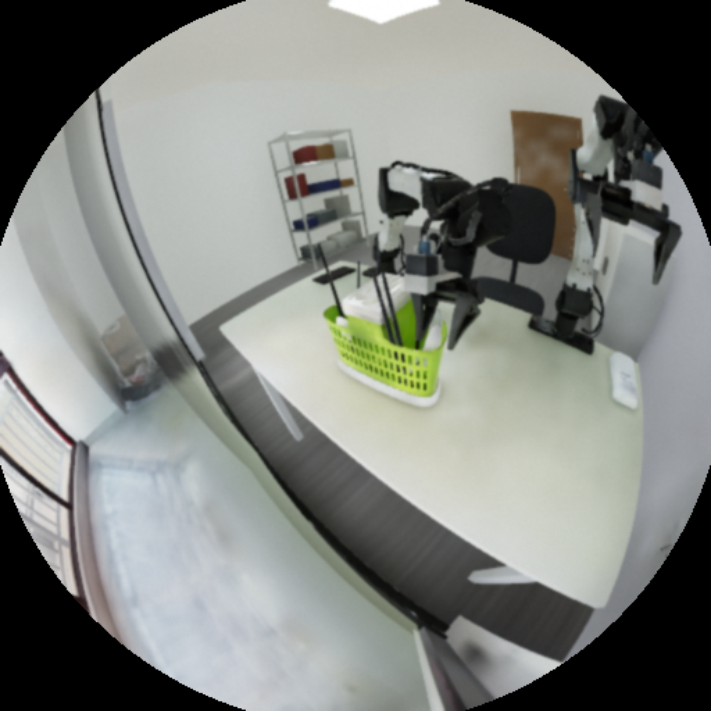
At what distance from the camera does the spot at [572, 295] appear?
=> 41.7 cm
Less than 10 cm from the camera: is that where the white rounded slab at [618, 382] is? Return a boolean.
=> false
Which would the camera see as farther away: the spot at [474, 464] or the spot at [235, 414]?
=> the spot at [235, 414]
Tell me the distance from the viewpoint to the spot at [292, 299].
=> 88.2 cm
